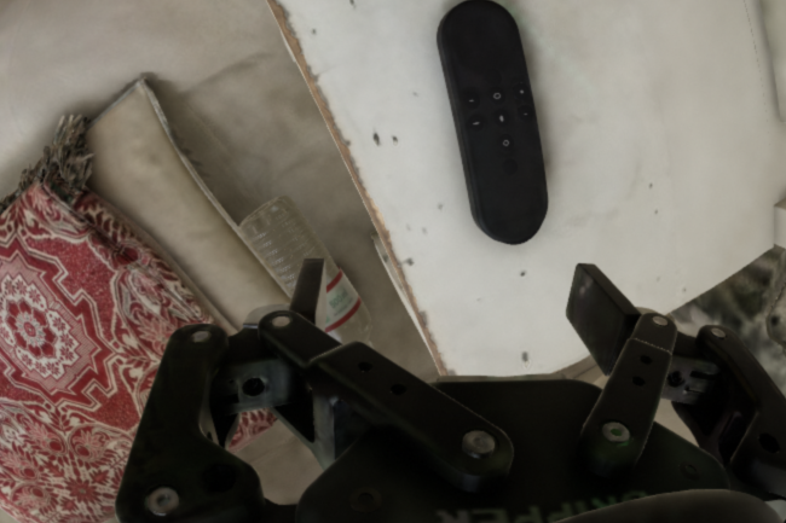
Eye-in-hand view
**From the jaws, how far left or right is the red patterned throw blanket at pixel 68,371, in inches? Answer in JSON. Use signs: + is left.**
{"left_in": 12.2}

**From the jaws, how far left or right is the beige cushion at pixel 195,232, in inches? Answer in JSON. Positive means left.**
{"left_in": 7.0}

**From the jaws, how far left or right is the black remote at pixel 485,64, in inches? Answer in JSON. Count left as positive.**
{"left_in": -0.8}

**From the jaws, how far left or right is the surface at 474,33, in inches? Answer in JSON. Count left as positive.**
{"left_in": -0.6}

**From the jaws, how far left or right is the surface at 227,4, in inches? Answer in JSON. Use signs: + is left.**
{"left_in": 5.9}

